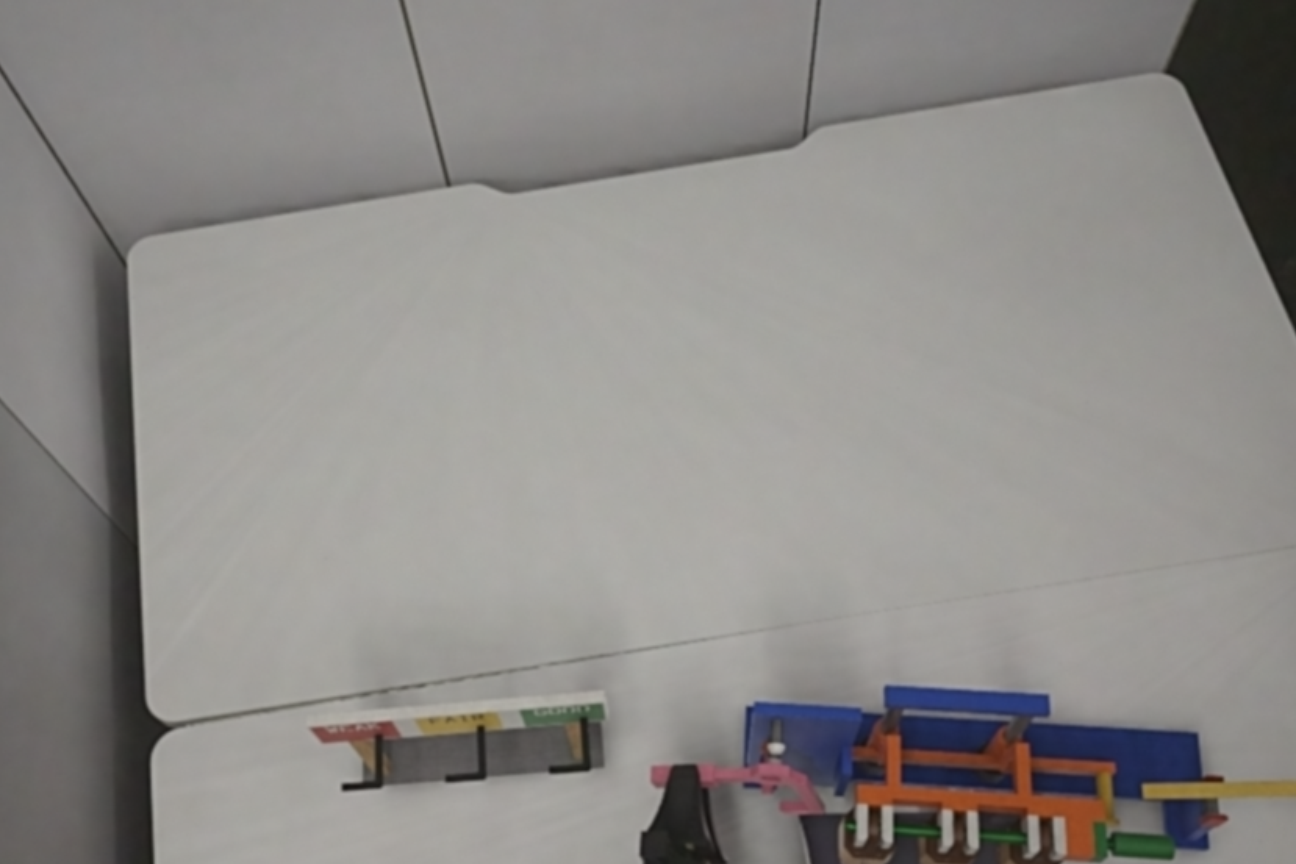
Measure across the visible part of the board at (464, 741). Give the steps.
True size ≈ 22.9 cm
Edges: (355, 751), (601, 730)
Size in the image = √((601 - 355)² + (751 - 730)²) = 247 px
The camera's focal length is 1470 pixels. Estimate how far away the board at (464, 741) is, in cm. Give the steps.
Distance from the camera = focal length · true size / size in the image = 1470 · 22.9 / 247 = 136.3 cm
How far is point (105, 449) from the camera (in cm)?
156.7
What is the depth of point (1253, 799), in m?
1.28
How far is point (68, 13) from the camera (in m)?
1.42
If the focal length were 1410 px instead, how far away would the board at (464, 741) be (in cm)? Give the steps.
Distance from the camera = focal length · true size / size in the image = 1410 · 22.9 / 247 = 130.7 cm
